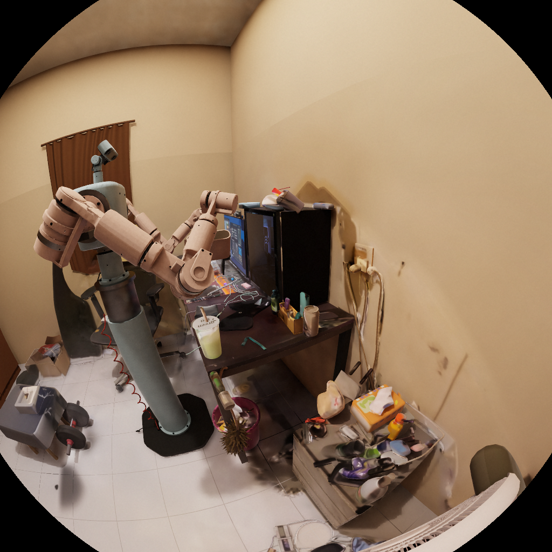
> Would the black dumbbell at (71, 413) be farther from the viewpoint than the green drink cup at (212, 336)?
yes
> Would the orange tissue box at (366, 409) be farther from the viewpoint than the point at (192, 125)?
no
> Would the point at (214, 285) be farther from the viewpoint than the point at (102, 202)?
yes
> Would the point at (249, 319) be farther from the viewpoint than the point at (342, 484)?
yes
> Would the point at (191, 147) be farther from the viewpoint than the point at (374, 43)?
yes
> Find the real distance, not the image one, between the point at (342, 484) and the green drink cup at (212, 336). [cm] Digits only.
62.0
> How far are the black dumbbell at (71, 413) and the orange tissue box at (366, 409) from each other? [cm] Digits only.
166.8
